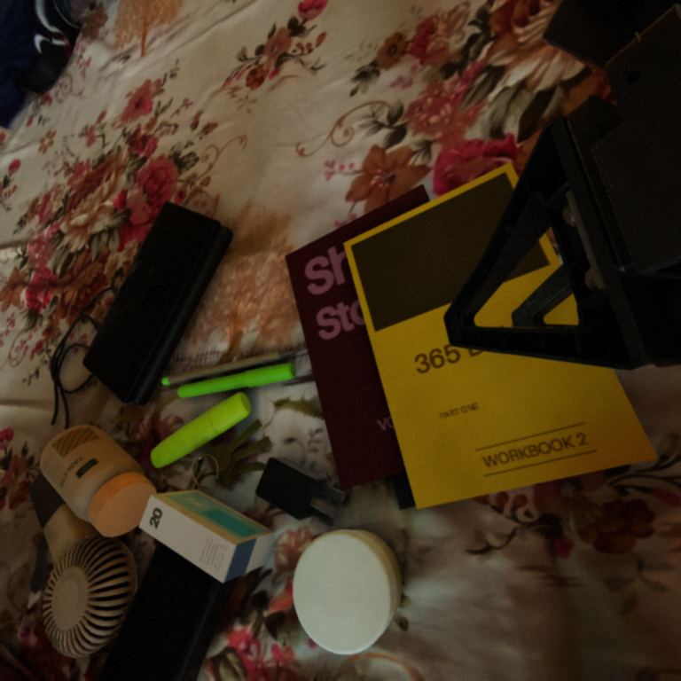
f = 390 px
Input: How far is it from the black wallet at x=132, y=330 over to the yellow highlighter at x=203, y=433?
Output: Approximately 133 mm.
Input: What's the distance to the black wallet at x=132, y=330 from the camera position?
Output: 375 mm from the camera.
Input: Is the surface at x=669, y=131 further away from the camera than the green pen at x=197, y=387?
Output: no
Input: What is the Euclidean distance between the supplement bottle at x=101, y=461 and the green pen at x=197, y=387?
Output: That's roughly 95 mm.
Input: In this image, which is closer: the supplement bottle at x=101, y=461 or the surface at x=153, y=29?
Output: It's the supplement bottle at x=101, y=461.
